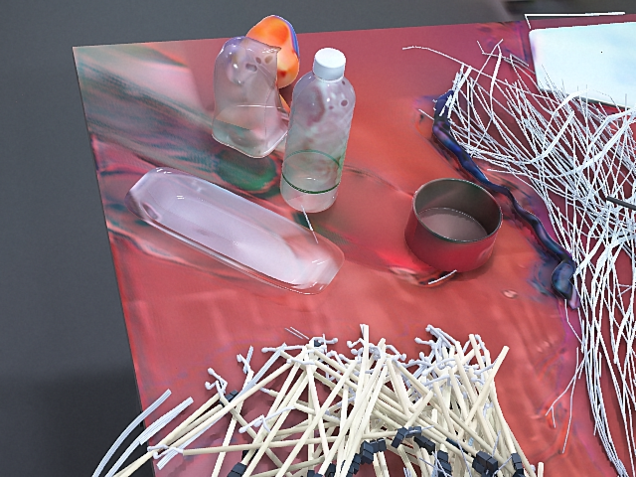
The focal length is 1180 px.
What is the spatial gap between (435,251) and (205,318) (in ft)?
0.854

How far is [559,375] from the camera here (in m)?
1.203

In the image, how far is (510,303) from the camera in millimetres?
1263

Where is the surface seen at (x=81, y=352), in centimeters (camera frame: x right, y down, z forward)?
(-39.0, 18.8, 194.7)

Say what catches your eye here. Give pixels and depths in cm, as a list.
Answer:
- translucent container (243,68): 130.8 cm
- dark blue strip (562,279): 127.8 cm
- translucent tray (197,218): 128.8 cm
- red round tin (445,214): 134.2 cm
- clear water bottle (319,156): 125.0 cm

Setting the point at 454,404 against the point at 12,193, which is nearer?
the point at 454,404

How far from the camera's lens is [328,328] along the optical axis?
120.7 cm

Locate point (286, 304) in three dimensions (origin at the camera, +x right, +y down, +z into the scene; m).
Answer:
(-0.032, 0.069, 1.222)

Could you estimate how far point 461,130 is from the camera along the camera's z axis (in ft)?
4.757

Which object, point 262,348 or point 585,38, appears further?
point 585,38

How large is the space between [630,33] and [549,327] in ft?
1.862

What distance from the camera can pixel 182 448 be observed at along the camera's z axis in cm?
105.3

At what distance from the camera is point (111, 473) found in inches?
41.45

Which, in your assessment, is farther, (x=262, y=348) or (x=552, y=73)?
(x=552, y=73)

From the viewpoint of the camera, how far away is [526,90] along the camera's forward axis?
152.1cm

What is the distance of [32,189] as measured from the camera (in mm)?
2188

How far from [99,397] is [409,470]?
0.954 m

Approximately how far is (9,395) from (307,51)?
0.769 meters
